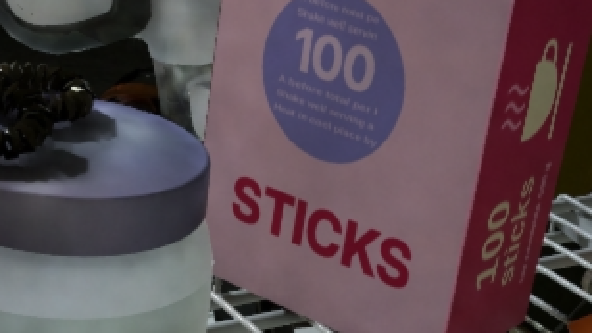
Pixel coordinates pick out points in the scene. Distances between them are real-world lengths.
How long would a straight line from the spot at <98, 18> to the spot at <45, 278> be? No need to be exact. Best guess: 38 cm.
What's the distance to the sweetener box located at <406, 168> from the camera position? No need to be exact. Estimated at 45 cm.
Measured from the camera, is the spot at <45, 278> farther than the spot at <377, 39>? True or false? false
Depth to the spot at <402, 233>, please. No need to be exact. Its depth is about 46 cm.
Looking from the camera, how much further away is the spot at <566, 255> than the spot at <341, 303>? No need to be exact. Something like 11 cm.
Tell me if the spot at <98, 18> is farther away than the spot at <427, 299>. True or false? true
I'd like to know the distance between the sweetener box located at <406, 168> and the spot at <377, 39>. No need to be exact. About 5 cm, straight-line.
